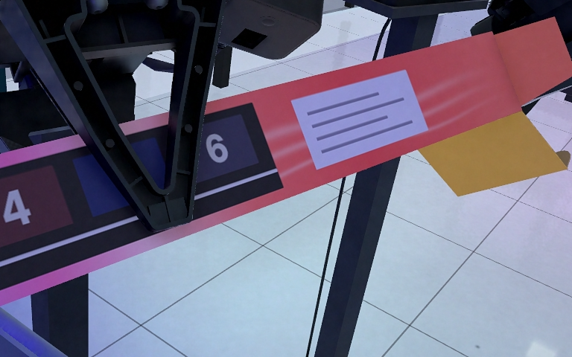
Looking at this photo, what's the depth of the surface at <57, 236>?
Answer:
18.1 cm
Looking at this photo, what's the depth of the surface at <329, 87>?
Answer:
24.2 cm
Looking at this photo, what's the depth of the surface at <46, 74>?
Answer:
18.0 cm
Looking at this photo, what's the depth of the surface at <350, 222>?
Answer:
99.5 cm
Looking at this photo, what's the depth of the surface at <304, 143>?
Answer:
23.1 cm
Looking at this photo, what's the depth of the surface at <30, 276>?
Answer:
17.5 cm
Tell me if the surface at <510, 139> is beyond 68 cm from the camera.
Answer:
no
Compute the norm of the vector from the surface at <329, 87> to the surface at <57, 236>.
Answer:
11.5 cm
